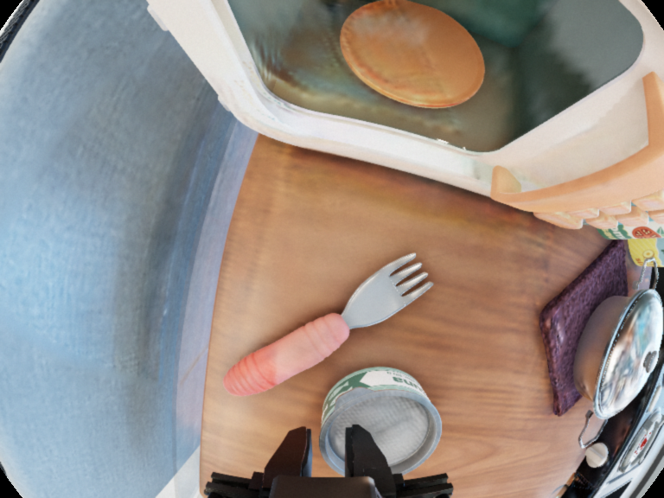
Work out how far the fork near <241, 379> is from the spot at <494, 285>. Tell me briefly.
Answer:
The distance of the fork near <241, 379> from the spot at <494, 285> is about 0.156 metres.
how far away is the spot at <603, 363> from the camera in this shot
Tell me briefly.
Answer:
The spot at <603, 363> is at a depth of 0.100 metres.
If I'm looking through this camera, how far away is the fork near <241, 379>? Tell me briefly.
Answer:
The estimated depth of the fork near <241, 379> from the camera is 0.129 metres.
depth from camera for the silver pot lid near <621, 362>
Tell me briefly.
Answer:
From the viewpoint of this photo, the silver pot lid near <621, 362> is 0.092 metres away.
